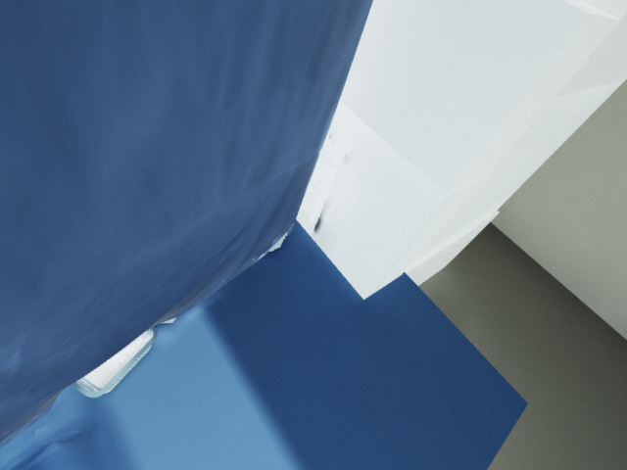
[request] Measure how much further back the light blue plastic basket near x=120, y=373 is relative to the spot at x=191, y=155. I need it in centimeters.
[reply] about 26.2 cm
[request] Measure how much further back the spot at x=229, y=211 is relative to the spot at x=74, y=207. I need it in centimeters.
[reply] about 44.0 cm
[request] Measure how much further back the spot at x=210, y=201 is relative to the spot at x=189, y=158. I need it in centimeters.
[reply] about 16.7 cm
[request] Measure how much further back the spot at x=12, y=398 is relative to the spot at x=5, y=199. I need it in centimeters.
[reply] about 24.8 cm
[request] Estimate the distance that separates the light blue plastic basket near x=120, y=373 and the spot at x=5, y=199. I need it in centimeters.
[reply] about 69.0 cm
